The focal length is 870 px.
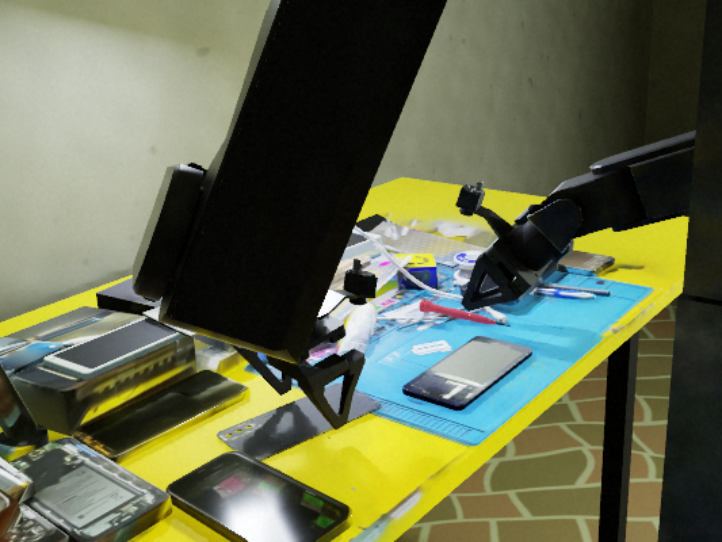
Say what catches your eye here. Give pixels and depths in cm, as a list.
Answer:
- black phone (210, 493): 75.6 cm
- red screwdriver (427, 308): 111.1 cm
- disassembled phone (104, 495): 75.2 cm

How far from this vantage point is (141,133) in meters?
1.422

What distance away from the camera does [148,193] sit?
4.770ft

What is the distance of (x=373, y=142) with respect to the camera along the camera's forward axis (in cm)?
47.5

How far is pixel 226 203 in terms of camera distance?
0.461 metres

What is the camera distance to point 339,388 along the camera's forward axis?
0.943 m

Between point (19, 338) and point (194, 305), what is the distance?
1.982 feet

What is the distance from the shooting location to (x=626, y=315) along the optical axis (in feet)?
3.604

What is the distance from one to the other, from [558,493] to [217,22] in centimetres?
127.7

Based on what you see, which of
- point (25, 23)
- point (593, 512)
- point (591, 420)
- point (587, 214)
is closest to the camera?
point (587, 214)

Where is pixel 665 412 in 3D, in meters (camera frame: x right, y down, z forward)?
(0.815, 0.378, 2.334)

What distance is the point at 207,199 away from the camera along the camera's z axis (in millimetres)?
462

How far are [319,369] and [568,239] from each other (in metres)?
0.346

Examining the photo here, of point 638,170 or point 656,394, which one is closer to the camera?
point 638,170

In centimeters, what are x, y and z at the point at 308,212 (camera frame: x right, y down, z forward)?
(-2.8, -3.2, 47.0)

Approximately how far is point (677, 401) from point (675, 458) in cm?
4.9

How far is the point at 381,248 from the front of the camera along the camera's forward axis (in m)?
1.173
